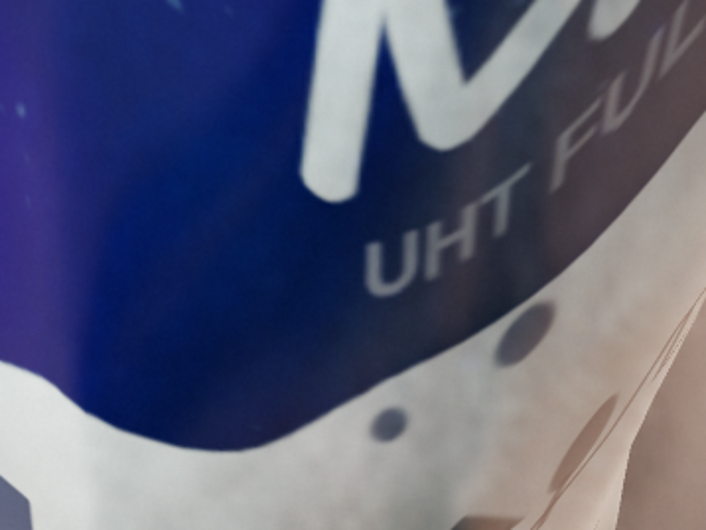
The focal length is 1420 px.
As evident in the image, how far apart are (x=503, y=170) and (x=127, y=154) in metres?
0.018

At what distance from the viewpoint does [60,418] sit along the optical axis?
8.1cm

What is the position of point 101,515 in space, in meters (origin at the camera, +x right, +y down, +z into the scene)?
(-0.015, 0.015, 0.084)

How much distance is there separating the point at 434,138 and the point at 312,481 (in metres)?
0.028

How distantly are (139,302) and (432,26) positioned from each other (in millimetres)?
25

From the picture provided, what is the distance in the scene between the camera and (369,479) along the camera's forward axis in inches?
3.20

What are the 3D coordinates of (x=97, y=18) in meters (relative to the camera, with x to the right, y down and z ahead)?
(-0.011, -0.011, 0.062)

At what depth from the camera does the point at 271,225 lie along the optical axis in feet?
0.213

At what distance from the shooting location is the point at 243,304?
6.9 centimetres

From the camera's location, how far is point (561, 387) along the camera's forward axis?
8.4cm

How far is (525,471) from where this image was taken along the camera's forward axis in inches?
3.65

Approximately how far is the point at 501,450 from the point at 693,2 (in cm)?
3.4

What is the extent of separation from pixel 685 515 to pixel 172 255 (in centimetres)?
13.8

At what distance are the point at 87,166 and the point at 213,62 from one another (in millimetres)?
11

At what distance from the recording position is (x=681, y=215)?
0.255 ft

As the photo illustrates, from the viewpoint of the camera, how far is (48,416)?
3.22 inches

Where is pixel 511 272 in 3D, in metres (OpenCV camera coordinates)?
(0.008, 0.000, 0.069)

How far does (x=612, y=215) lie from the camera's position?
0.232ft
